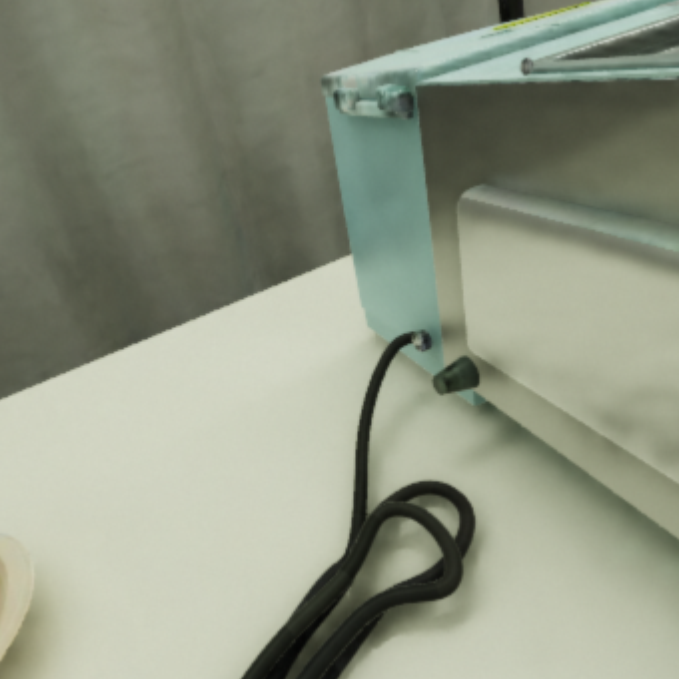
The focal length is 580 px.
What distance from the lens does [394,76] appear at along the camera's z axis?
0.330 m

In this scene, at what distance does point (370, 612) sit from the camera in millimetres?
255

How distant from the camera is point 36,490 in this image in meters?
0.406

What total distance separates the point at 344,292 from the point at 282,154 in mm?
317

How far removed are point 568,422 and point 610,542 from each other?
0.062 meters

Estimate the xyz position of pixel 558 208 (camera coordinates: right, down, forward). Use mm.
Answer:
(80, -48, 239)

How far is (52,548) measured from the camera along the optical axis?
348 millimetres

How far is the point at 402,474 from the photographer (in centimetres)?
35.6

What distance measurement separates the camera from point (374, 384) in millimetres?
383

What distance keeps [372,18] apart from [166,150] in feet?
1.107

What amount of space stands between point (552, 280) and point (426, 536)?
14.9cm

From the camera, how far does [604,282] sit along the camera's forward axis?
22.0cm

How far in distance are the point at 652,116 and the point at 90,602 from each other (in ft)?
1.117

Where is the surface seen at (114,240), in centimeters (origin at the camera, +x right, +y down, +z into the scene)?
(-31.9, -13.2, 77.7)

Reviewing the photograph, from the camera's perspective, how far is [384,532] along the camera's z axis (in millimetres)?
317

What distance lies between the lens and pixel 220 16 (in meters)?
0.751

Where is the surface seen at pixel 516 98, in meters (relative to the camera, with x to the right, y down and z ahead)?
(0.066, -0.093, 0.251)
